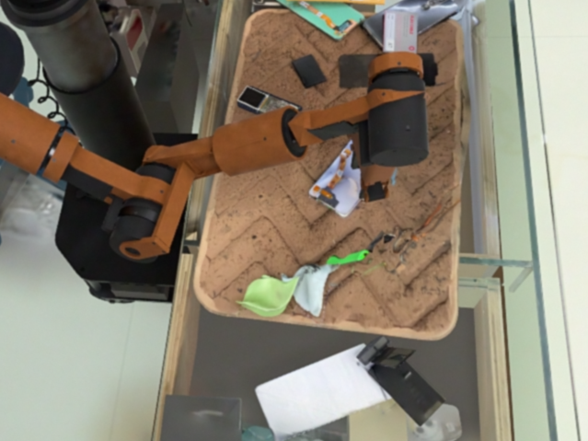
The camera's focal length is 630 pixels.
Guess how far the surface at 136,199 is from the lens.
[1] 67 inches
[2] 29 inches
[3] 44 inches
2
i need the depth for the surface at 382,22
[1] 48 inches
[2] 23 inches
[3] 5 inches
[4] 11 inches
1
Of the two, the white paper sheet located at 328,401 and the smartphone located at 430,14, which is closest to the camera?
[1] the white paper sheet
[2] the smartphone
1
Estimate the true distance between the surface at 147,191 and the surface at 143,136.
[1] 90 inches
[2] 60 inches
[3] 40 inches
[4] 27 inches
4
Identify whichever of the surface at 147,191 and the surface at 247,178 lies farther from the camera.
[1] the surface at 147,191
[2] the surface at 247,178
2
